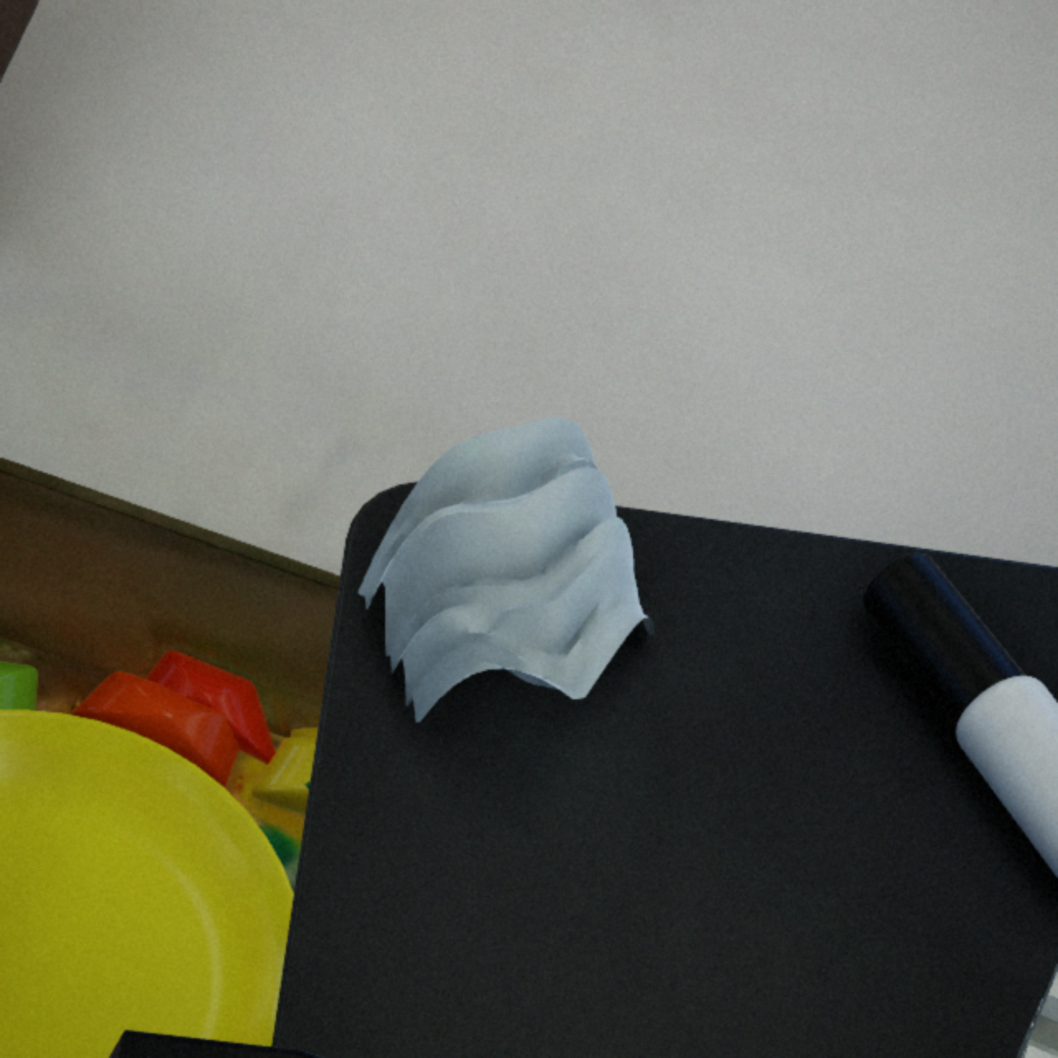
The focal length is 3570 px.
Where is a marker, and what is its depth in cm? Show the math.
Pixel: (916, 595)
Edges: (956, 732), (1031, 677)
Size in the image = √((1031 − 956)² + (732 − 677)²) = 93 px
Real size ≈ 1.6 cm
Distance from the camera = focal length × real size / size in the image = 3570 × 1.6 / 93 = 61.4 cm
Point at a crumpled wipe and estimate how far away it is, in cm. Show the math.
Pixel: (526, 531)
Edges: (385, 626), (626, 526)
Size in the image = √((626 − 385)² + (626 − 526)²) = 261 px
Real size ≈ 4.5 cm
Distance from the camera = focal length × real size / size in the image = 3570 × 4.5 / 261 = 61.6 cm
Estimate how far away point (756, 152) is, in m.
1.713
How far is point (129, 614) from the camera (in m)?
1.307
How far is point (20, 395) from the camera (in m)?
1.563
